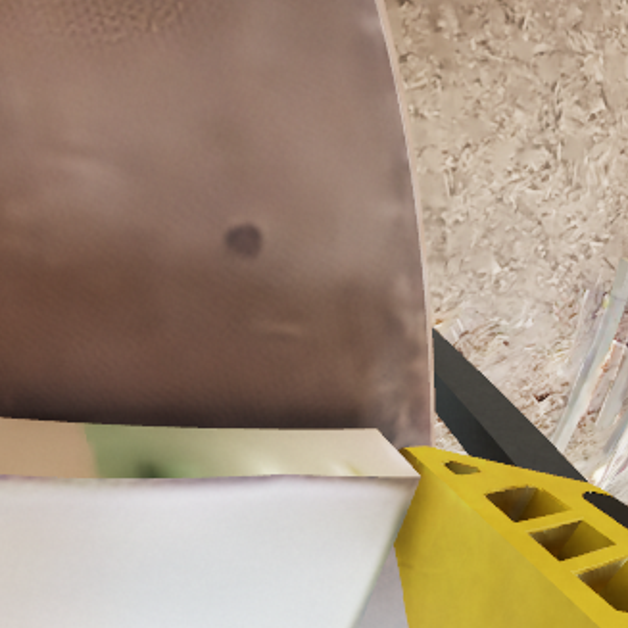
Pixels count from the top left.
| the pale rectangular block @ (183, 567) depth (from camera) | 8.4 centimeters. |
| the surface at (252, 623) observed depth | 9.4 centimeters. |
| the surface at (204, 548) depth (from camera) | 8.4 centimeters. |
| the surface at (6, 588) camera depth | 7.6 centimeters. |
| viewer distance to the surface at (8, 440) | 7.7 centimeters. |
| depth to the surface at (603, 415) | 122.2 centimeters. |
